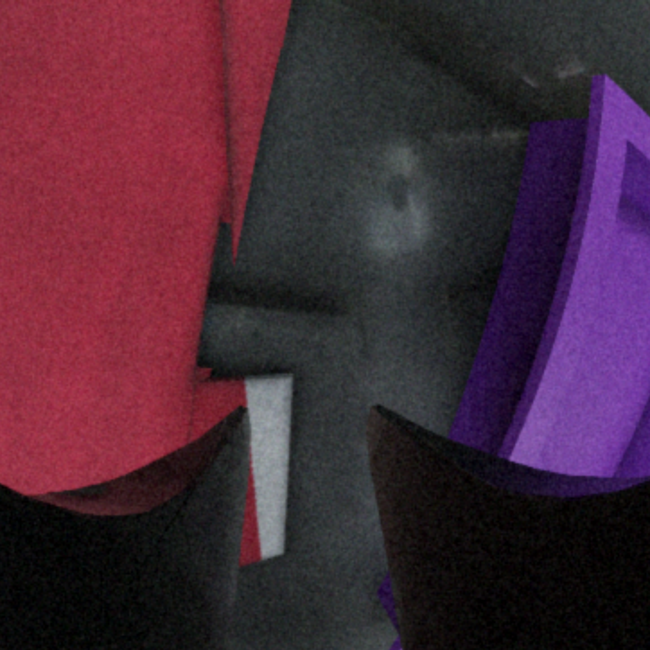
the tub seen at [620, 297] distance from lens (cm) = 23.3
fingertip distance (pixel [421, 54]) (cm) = 16.4
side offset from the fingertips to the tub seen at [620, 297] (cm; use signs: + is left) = -22.9
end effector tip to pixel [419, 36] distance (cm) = 17.1
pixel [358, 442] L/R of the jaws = right
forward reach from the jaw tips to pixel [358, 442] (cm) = 4.5
